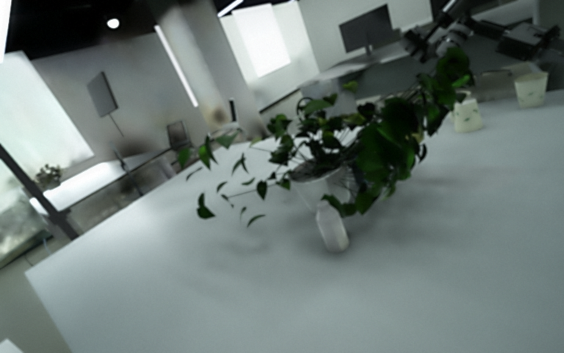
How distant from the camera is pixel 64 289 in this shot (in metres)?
0.91

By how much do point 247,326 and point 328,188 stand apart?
345 mm

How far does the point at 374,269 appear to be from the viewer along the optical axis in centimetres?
50.5

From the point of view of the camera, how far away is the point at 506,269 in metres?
0.41

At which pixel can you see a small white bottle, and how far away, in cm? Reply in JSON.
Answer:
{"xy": [325, 219], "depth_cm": 55.0}

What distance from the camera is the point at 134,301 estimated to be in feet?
2.30

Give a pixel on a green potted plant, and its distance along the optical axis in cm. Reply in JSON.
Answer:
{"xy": [375, 154], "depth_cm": 50.2}

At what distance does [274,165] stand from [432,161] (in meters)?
0.64

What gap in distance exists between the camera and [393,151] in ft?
1.70

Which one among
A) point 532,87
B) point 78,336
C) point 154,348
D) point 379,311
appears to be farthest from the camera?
point 532,87

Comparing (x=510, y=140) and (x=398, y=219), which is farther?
(x=510, y=140)

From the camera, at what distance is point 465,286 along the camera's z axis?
1.357 ft

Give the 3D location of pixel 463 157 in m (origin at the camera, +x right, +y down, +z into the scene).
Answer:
(0.469, -0.048, 0.715)

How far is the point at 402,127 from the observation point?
20.54 inches

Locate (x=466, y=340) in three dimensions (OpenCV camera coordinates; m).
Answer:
(0.234, 0.208, 0.351)

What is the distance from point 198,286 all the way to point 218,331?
0.540 ft

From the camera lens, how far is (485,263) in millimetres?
434

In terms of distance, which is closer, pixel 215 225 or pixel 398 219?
pixel 398 219

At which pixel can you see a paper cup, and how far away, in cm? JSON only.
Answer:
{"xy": [466, 120], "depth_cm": 81.1}

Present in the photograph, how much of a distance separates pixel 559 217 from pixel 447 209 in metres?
0.16
